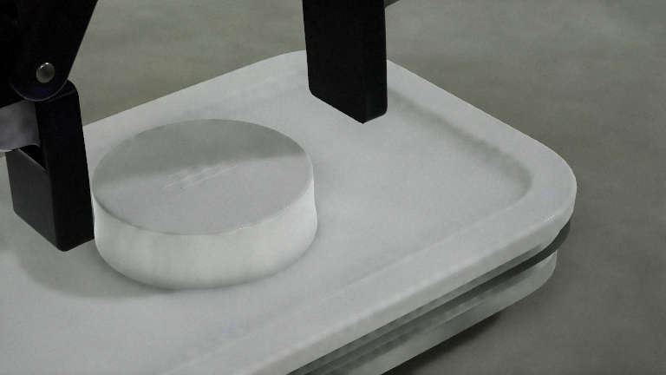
The surface at (143, 248) has a depth from the camera of 358 mm.
The distance between the lens and the surface at (298, 245) is 368 mm.
The segment joining the surface at (479, 3) and the surface at (143, 248) has a length of 213 mm.
Comparing how far the surface at (309, 46) and the surface at (479, 3) are from the camera, the nearer is the surface at (309, 46).
In camera coordinates, the surface at (365, 81) has a depth of 374 mm.
